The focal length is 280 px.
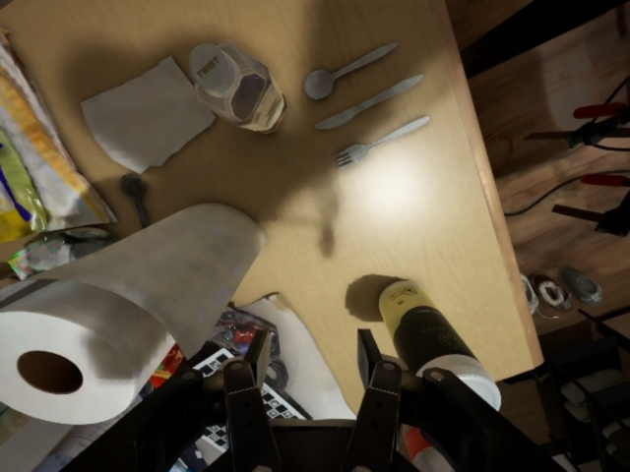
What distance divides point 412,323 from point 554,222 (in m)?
1.273

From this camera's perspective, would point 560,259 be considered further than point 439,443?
Yes

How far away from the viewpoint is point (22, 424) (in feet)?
1.381

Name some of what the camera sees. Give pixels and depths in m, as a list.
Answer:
- clear bottle (262,95): 0.252 m
- black spoon (134,188): 0.439 m
- shoe rack (618,406): 1.064 m
- white napkin (129,136): 0.415 m
- white paper towel roll (95,335): 0.192 m

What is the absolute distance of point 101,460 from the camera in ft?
0.255

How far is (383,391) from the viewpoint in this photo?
10.1 centimetres

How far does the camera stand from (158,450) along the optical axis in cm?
9.6

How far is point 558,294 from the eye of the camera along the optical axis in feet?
3.946

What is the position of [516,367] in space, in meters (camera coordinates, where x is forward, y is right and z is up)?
(0.537, 0.388, -0.253)

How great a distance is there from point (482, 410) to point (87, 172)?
1.828 ft

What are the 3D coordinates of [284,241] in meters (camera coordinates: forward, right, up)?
(0.465, -0.050, -0.009)

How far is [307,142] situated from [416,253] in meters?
0.254

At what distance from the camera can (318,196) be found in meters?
0.441

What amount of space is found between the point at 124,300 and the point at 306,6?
408mm

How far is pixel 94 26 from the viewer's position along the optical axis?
1.232 ft

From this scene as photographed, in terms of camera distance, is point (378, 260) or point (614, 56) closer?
point (378, 260)

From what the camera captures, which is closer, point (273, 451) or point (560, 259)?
point (273, 451)

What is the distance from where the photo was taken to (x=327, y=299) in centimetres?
49.7
